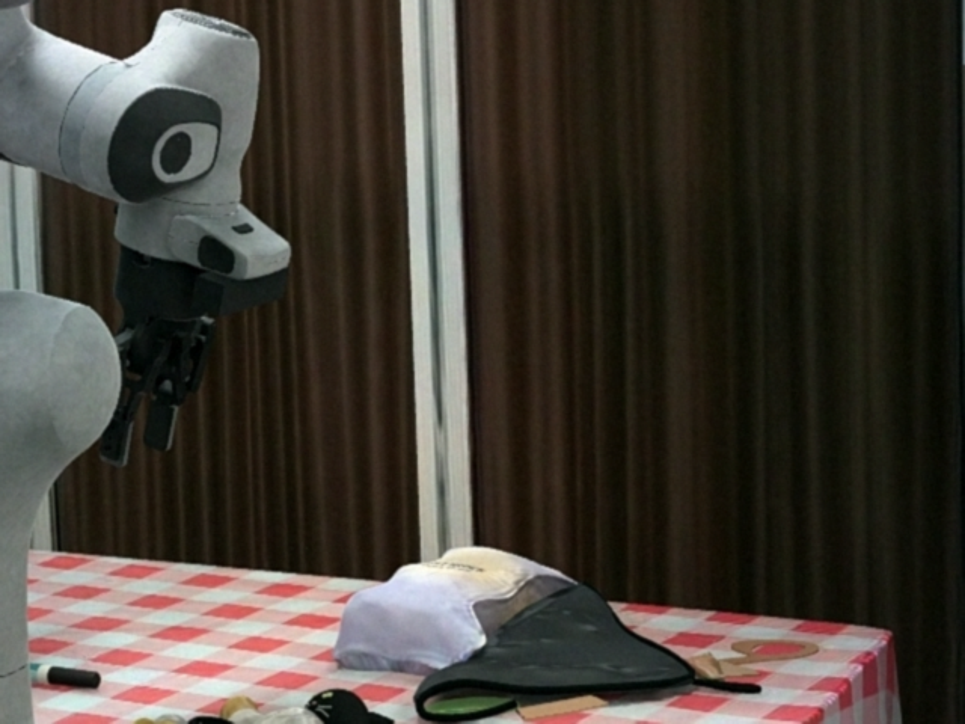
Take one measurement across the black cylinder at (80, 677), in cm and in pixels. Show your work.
Physical size ~ 4.6 cm
Opposite edges: (46, 674), (100, 680)
Size in pixels = sqrt((100 - 46)**2 + (680 - 674)**2) = 54 px
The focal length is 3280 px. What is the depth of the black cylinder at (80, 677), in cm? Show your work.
Distance = focal length * physical size / size in pixels = 3280 * 4.6 / 54 = 279.4 cm
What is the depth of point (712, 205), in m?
3.04
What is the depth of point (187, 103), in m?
2.35
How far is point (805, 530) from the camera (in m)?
3.07
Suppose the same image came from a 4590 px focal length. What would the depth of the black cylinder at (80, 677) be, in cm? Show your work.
Distance = focal length * physical size / size in pixels = 4590 * 4.6 / 54 = 391.0 cm
